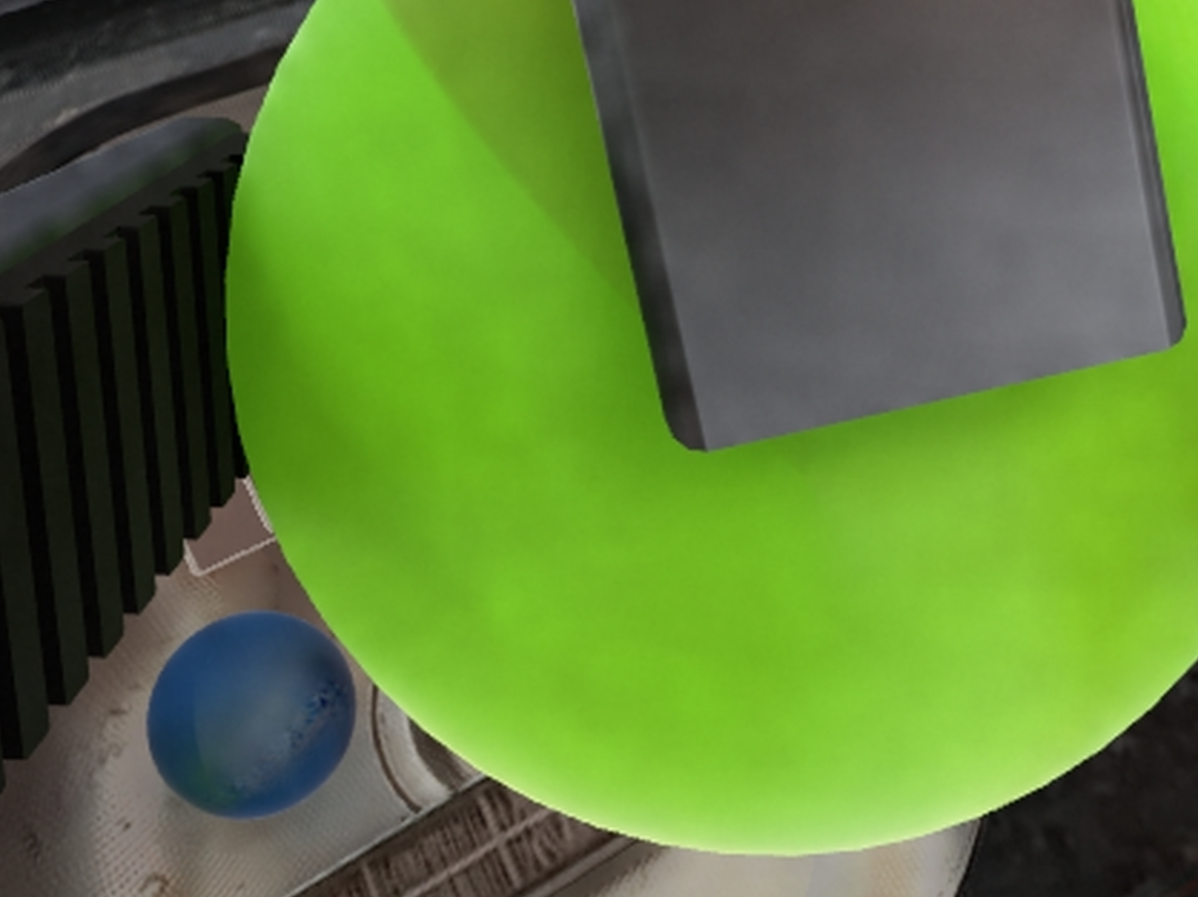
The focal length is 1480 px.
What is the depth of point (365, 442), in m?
0.074
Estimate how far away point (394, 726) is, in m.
0.552
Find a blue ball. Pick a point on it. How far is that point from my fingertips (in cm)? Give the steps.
Where the fingertips would meet: pixel (772, 254), depth ~ 11.1 cm
Blue ball: pixel (233, 712), depth ~ 48.8 cm
Ahead = object depth - fingertip depth = 48.8 - 11.1 = 37.7 cm
Right of the fingertips ~ -17.1 cm
Down from the fingertips ~ 15.3 cm
Straight-line distance = sqrt(ahead**2 + right**2 + down**2) = sqrt(37.7**2 + (-17.1)**2 + 15.3**2) = 44.1 cm
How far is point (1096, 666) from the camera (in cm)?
7.7
